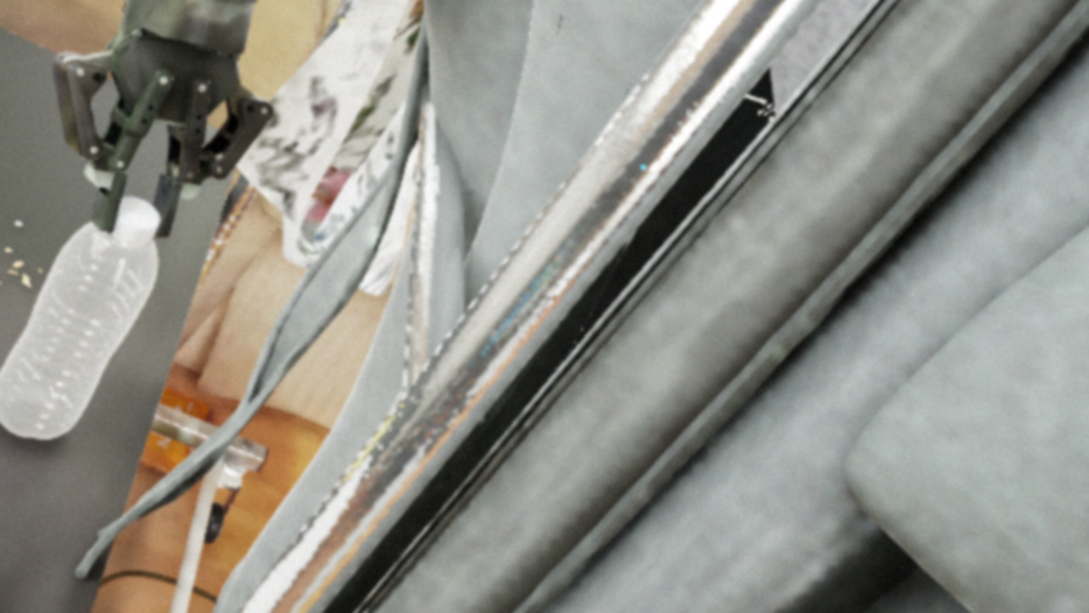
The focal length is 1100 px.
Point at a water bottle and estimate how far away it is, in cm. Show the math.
Location: (118, 282)
Edge pixels: (33, 311), (113, 351)
Apparent size = sqrt((113 - 33)**2 + (351 - 311)**2) = 89 px
True size ~ 5.6 cm
Depth = focal length * true size / apparent size = 1100 * 5.6 / 89 = 69.2 cm
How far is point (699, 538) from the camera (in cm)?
33.3
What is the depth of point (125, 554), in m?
1.27
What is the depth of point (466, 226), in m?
0.48
